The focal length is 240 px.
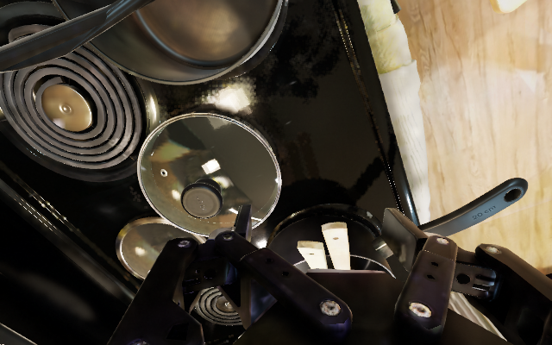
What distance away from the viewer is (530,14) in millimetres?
1056

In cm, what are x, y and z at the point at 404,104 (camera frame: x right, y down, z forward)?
(20.8, -11.0, 39.3)

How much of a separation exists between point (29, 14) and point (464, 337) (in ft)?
1.51

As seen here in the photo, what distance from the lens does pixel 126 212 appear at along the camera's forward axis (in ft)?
1.35

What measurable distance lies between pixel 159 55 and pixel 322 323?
0.978ft

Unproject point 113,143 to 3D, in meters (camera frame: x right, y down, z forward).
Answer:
(-0.232, -0.041, 0.345)

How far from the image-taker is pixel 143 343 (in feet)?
0.20

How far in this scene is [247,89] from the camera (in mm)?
323

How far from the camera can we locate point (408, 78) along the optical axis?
36.9 cm

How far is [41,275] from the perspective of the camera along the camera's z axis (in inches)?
15.18

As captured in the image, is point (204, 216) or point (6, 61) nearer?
point (6, 61)

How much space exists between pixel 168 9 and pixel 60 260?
44.2cm

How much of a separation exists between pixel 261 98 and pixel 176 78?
140mm

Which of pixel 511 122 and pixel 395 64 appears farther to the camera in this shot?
pixel 511 122

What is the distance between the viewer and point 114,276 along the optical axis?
18.76 inches

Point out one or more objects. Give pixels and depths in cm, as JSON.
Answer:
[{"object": "glass lid", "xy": [222, 174], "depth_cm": 32.5}, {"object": "wooden spoon", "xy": [315, 260], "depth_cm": 28.8}]

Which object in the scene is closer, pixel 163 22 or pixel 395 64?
pixel 163 22

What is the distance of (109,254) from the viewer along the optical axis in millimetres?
457
